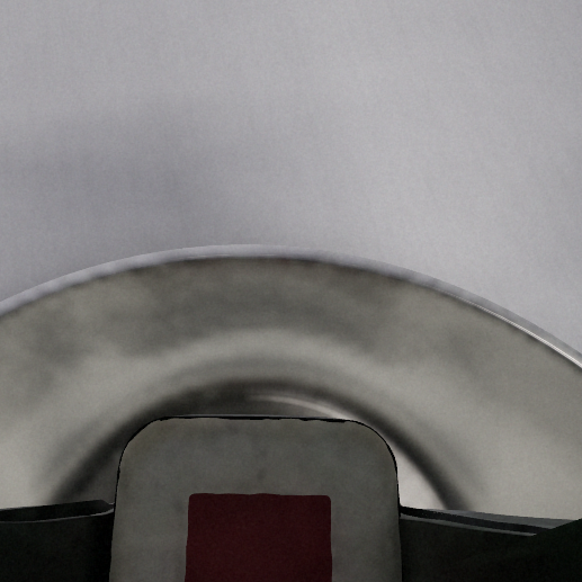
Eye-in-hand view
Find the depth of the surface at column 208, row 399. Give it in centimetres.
about 10.5 centimetres
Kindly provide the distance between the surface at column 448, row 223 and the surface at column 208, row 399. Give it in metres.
about 0.080 metres
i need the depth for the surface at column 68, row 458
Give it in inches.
about 3.8 inches
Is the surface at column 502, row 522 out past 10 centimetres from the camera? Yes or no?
no
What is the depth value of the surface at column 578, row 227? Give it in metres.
about 0.132 metres
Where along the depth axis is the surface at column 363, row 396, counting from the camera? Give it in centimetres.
about 10.3 centimetres
